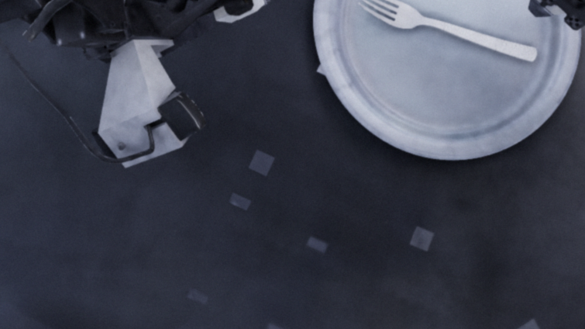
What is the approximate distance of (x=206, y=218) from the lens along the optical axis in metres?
0.822

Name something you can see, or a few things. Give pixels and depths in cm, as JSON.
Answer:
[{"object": "white fork", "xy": [406, 18], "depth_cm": 85.1}]

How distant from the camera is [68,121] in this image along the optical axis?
1.861ft

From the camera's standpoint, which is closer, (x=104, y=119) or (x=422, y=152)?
(x=104, y=119)

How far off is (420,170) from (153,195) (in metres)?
0.256

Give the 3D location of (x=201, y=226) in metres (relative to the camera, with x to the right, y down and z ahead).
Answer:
(-0.085, 0.059, 0.821)

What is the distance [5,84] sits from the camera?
2.705ft

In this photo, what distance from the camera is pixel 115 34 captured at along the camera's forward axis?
58.2 centimetres

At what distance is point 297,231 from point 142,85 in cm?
29.3

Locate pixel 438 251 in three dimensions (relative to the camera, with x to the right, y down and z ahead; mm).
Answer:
(140, 84, 833)

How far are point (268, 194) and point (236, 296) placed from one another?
0.100 m

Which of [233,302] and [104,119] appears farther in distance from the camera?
[233,302]

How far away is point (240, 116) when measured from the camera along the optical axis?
0.835 meters

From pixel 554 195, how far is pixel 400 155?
157mm

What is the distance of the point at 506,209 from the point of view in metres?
0.841

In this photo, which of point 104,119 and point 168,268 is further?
point 168,268

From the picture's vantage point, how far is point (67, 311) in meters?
0.805

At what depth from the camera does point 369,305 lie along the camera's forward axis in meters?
0.823
